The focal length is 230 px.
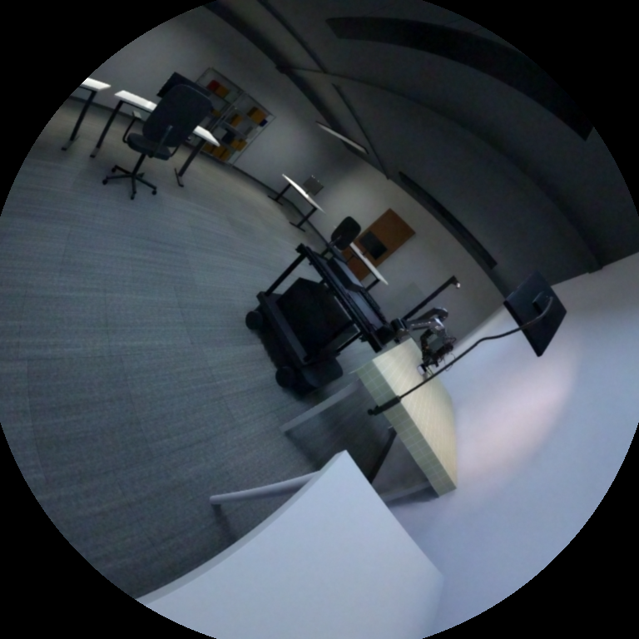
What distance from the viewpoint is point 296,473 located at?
3.684ft

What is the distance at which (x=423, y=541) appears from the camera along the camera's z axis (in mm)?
532

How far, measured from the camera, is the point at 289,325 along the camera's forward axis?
165.7 centimetres

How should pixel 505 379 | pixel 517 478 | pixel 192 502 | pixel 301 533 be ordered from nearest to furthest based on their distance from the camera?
pixel 301 533, pixel 517 478, pixel 192 502, pixel 505 379

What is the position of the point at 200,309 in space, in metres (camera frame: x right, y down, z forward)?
(-0.803, -0.065, 1.426)

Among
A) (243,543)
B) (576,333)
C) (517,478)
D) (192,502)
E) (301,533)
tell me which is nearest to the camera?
(243,543)

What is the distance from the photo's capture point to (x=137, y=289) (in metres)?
1.08

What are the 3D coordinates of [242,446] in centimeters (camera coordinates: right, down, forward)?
(-39.6, 65.2, 102.1)

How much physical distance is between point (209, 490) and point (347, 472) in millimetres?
738

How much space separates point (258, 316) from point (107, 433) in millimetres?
1247

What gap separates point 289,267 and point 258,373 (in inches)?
29.62

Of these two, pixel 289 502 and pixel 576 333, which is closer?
pixel 289 502

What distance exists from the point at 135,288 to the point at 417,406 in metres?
1.70

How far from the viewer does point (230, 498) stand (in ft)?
2.01

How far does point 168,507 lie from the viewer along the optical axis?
1.799 feet

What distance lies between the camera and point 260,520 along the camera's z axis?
772mm

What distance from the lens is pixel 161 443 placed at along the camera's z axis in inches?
28.41

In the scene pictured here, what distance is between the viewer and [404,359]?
55.58 inches

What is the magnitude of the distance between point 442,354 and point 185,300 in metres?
1.76

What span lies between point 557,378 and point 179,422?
77.92 inches

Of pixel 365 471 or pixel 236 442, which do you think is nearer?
pixel 236 442

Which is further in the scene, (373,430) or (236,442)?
(373,430)

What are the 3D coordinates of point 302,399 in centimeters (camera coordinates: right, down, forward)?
(-12.5, 58.7, 161.8)
